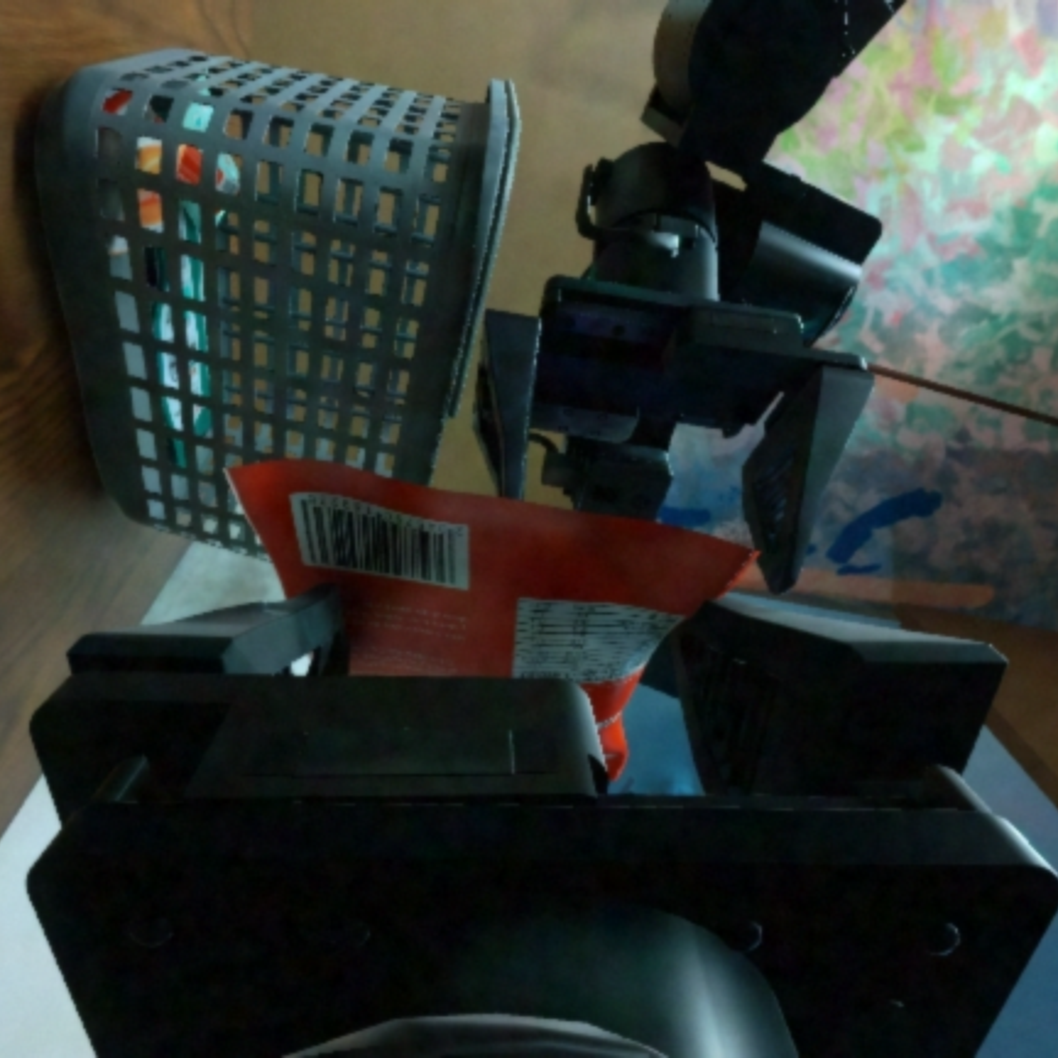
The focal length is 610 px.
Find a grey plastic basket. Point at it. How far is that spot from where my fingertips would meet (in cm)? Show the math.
Where the fingertips would meet: at (514, 602), depth: about 16.3 cm
Grey plastic basket: at (116, 383), depth: about 44.1 cm
Ahead = object depth - fingertip depth = 44.1 - 16.3 = 27.8 cm
Right of the fingertips: about -28.0 cm
Down from the fingertips: about -12.5 cm
Total distance = sqrt(ahead^2 + right^2 + down^2) = sqrt(27.8^2 + (-28.0)^2 + (-12.5)^2) = 41.4 cm
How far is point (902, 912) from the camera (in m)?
0.06
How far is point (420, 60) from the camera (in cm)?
71.1
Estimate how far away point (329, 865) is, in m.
0.06
